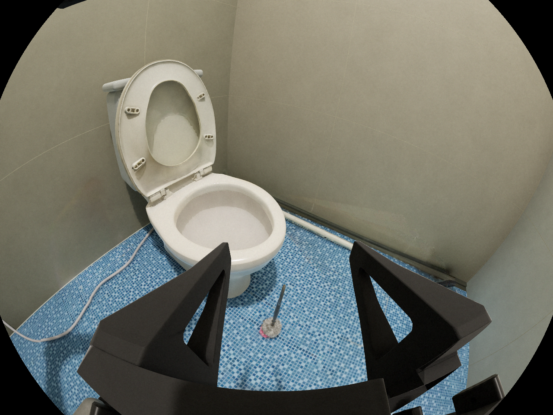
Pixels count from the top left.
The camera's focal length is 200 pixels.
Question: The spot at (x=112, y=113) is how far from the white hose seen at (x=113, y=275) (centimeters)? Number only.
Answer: 69.7

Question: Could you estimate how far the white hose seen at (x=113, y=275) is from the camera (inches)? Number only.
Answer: 27.5

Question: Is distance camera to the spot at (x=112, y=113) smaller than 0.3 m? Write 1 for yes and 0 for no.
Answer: 0

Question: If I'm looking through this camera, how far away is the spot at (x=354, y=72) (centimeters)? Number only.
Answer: 74.1

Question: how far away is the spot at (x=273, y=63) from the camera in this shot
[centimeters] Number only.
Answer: 90.2

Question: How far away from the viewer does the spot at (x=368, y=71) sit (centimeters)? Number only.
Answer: 70.4

